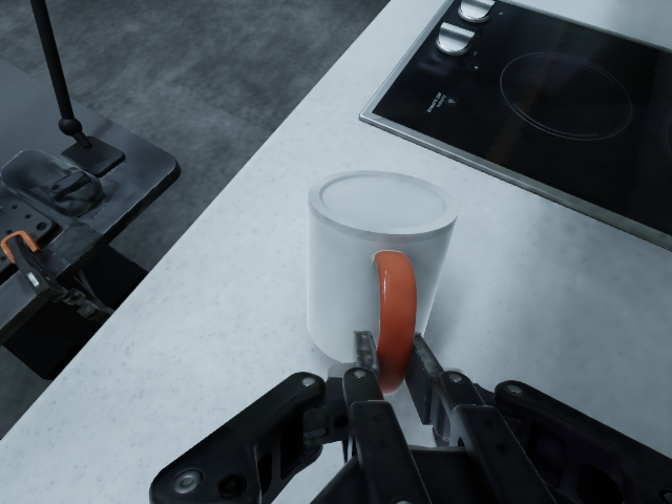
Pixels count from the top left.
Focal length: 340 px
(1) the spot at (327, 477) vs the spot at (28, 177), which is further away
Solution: spot at (28, 177)
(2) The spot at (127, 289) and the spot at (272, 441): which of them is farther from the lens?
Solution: spot at (127, 289)
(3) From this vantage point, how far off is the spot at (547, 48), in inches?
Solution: 16.3
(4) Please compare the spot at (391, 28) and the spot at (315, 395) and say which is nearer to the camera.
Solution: spot at (315, 395)
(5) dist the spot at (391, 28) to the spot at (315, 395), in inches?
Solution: 18.7
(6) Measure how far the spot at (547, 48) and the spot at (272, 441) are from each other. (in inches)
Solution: 20.5
